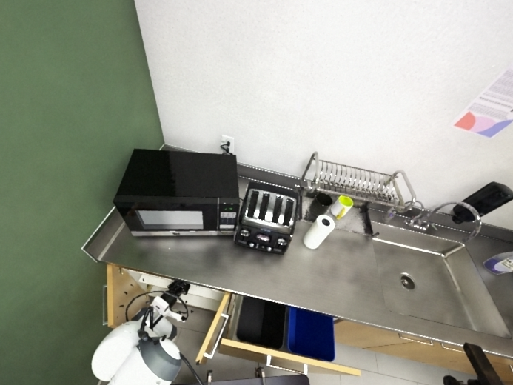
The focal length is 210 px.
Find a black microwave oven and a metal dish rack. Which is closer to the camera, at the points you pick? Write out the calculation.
Black microwave oven: at (205, 183), depth ≈ 90.1 cm
Metal dish rack: at (360, 218), depth ≈ 124.0 cm
Depths: 90.1 < 124.0
Closer: black microwave oven
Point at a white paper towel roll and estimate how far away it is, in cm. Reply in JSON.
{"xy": [312, 235], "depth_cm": 103.8}
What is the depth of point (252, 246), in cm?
101.2
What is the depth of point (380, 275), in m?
1.27
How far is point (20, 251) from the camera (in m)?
0.60
